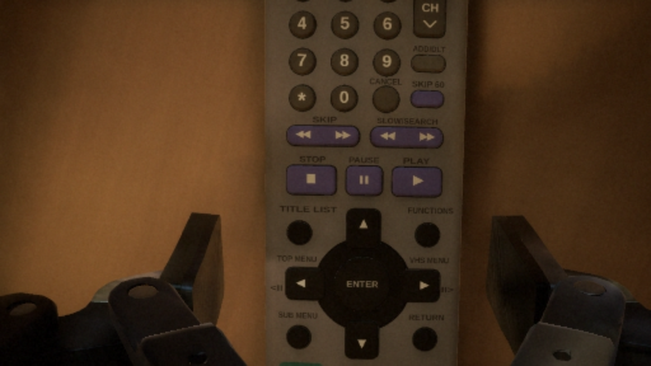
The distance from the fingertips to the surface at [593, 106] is 82 mm.
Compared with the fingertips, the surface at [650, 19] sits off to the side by 82 mm right.
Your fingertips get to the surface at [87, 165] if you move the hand 76 mm left, 8 mm up and 34 mm forward.
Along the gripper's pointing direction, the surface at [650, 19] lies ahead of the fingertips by 40 mm.
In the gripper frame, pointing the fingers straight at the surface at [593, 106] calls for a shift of 68 mm right and 25 mm up.
